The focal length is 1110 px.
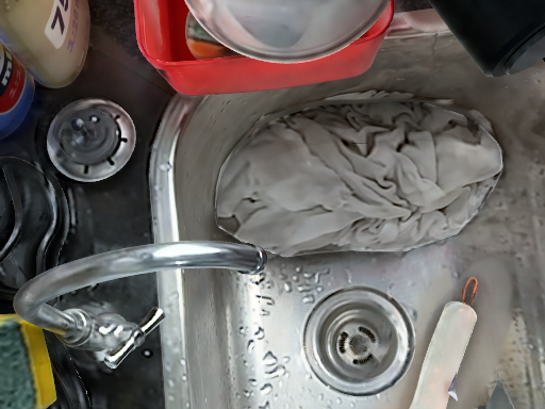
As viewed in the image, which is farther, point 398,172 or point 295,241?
point 295,241

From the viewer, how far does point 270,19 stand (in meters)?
0.725

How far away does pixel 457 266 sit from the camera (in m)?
1.012

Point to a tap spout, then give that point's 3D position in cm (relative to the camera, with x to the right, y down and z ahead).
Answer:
[257,256], at (-0.9, 3.1, 66.4)

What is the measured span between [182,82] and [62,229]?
144 millimetres

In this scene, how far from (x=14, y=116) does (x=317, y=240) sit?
0.993 feet

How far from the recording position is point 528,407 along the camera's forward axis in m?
0.952

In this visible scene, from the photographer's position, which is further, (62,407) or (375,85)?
(375,85)

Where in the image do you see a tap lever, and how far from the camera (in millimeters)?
[117,357], 753 millimeters

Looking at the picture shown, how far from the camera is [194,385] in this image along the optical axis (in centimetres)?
82.8

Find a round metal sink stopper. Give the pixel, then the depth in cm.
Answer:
(77, 136), 83.4 cm

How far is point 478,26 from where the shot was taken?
1.737ft

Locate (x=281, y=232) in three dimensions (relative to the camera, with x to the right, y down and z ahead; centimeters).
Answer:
(0.8, 2.6, 100.7)

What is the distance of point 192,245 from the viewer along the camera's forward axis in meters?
0.622

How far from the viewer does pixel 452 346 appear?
3.213ft

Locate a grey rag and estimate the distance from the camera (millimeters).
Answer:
(425,190), 961 millimeters

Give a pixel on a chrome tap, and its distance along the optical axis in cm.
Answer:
(98, 339), 77.1 cm

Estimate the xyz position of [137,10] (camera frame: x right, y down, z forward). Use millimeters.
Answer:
(-95, -138, 784)

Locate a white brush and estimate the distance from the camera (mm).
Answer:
(442, 373), 974 mm

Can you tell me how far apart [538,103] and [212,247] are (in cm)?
43.9

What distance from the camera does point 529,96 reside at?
0.962 m

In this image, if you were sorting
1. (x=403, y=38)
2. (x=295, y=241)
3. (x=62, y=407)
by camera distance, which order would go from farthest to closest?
(x=295, y=241), (x=403, y=38), (x=62, y=407)

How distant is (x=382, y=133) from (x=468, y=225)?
5.05 inches
